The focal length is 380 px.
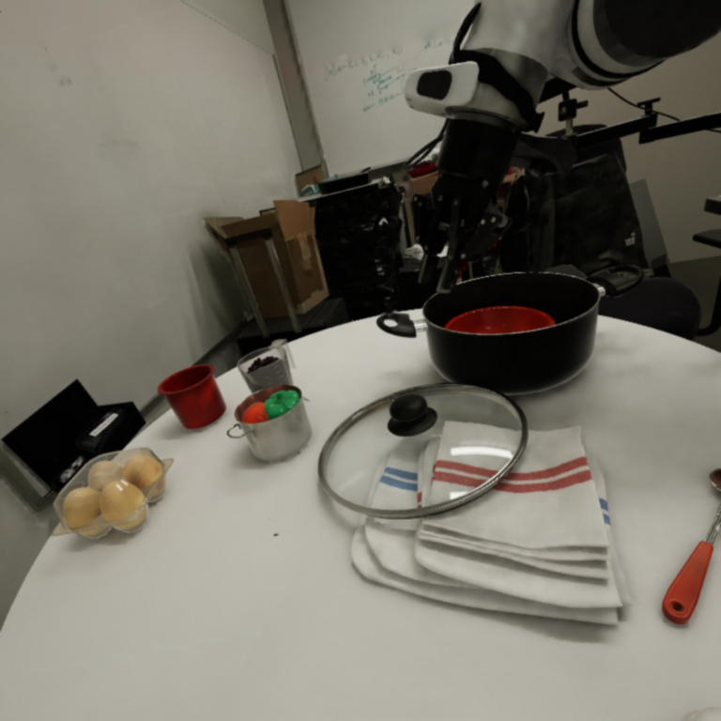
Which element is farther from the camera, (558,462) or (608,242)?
(608,242)

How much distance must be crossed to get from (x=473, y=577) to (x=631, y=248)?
1.921 meters

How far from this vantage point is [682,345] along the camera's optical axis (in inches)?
21.40

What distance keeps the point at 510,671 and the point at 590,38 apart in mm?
484

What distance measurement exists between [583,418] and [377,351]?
0.379 metres

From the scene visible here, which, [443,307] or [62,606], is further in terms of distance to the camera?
[443,307]

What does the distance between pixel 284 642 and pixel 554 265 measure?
1.785m

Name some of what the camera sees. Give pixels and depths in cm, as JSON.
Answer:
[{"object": "red mug", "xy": [204, 407], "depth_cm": 61.0}, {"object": "white striped towels", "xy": [496, 546], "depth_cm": 29.4}, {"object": "black pot", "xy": [576, 321], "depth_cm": 46.3}, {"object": "glass lid", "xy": [369, 456], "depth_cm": 41.5}, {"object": "steel container", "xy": [266, 437], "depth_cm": 48.8}]

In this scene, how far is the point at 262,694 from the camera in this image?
0.276 meters

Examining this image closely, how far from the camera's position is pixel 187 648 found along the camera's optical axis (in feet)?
1.039

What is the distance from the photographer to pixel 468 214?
40.4 cm

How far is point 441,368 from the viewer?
22.12 inches

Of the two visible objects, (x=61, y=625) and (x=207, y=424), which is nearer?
(x=61, y=625)

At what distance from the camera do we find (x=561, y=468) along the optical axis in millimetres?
339

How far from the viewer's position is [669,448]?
0.390 meters

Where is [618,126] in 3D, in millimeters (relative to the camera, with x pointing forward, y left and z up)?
(712, -485, 441)

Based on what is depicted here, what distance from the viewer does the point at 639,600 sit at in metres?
0.277

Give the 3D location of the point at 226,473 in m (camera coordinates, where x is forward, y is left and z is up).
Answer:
(0.509, 0.180, -0.152)
